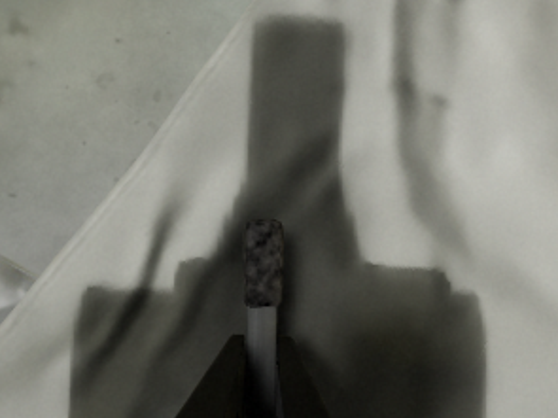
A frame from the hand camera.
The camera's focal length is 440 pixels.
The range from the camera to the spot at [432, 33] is 12.2 centimeters.
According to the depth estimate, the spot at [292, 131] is 12.1 centimeters from the camera.
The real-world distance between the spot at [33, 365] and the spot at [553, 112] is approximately 15.7 centimeters.
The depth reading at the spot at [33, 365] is 12.0 centimeters.
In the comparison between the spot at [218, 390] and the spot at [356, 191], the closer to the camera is the spot at [218, 390].
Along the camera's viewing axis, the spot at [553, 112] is 12.2 centimeters out.
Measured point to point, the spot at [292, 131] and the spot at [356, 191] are 2.5 centimeters apart.
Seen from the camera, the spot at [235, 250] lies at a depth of 12.1 centimeters.
